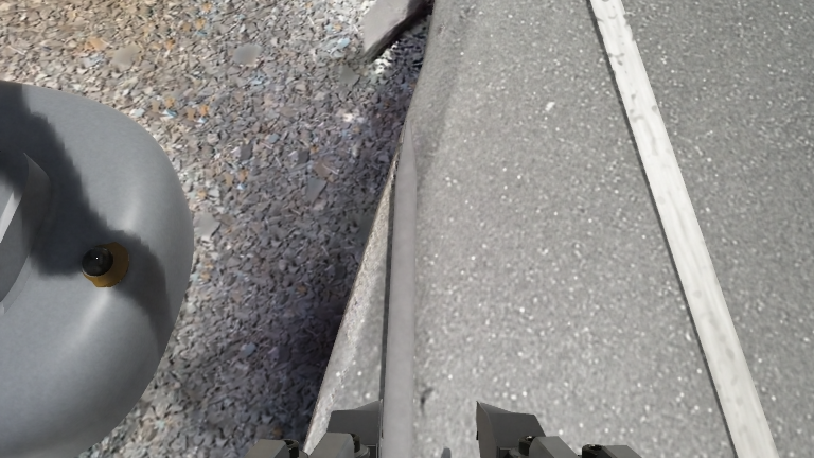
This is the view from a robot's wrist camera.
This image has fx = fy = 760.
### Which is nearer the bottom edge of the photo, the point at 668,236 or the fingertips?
The fingertips.

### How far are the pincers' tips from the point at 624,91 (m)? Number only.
0.16

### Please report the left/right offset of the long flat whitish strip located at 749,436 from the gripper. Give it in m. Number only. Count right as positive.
0.11

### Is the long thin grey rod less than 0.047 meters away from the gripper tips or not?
Yep.

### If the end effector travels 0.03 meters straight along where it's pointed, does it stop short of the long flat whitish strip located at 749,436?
Nope.

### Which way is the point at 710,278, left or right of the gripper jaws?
right

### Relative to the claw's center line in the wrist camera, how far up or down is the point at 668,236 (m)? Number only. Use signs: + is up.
0.05

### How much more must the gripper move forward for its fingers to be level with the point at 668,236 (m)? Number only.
0.06

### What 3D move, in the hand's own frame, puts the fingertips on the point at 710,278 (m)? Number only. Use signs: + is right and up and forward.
0.10, 0.03, 0.05

